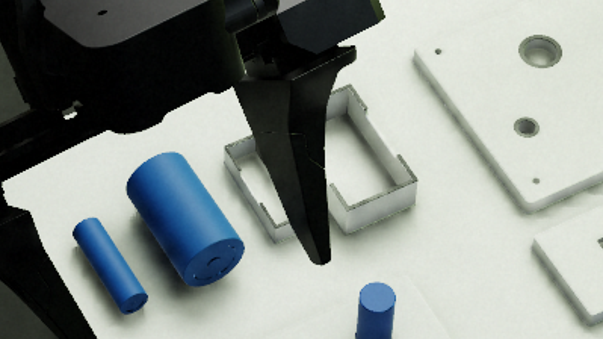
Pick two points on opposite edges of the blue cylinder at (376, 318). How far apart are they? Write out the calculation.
Physical span ~ 1.6 cm
Edges: (357, 317), (394, 319)
Span in pixels = sqrt((394 - 357)**2 + (319 - 317)**2) = 37 px
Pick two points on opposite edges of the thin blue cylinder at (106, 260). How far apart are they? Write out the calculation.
Physical span ~ 5.1 cm
Edges: (81, 221), (138, 310)
Span in pixels = sqrt((138 - 81)**2 + (310 - 221)**2) = 106 px
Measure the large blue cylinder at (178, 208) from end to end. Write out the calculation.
Physical span ~ 6.6 cm
Edges: (146, 160), (223, 276)
Span in pixels = sqrt((223 - 146)**2 + (276 - 160)**2) = 139 px
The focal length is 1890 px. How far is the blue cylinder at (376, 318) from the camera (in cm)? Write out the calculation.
Distance = focal length * physical span / span in pixels = 1890 * 1.6 / 37 = 81.7 cm
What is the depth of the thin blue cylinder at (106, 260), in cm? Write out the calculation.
Distance = focal length * physical span / span in pixels = 1890 * 5.1 / 106 = 90.9 cm
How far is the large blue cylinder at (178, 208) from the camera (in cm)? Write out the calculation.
Distance = focal length * physical span / span in pixels = 1890 * 6.6 / 139 = 89.7 cm
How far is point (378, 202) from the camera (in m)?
0.893
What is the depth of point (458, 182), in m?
0.918
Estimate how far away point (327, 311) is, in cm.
86.2
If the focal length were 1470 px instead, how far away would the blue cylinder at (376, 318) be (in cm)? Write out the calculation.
Distance = focal length * physical span / span in pixels = 1470 * 1.6 / 37 = 63.6 cm
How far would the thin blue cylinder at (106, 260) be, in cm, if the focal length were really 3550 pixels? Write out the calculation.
Distance = focal length * physical span / span in pixels = 3550 * 5.1 / 106 = 170.8 cm
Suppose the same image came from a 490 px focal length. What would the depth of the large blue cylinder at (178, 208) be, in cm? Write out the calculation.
Distance = focal length * physical span / span in pixels = 490 * 6.6 / 139 = 23.3 cm
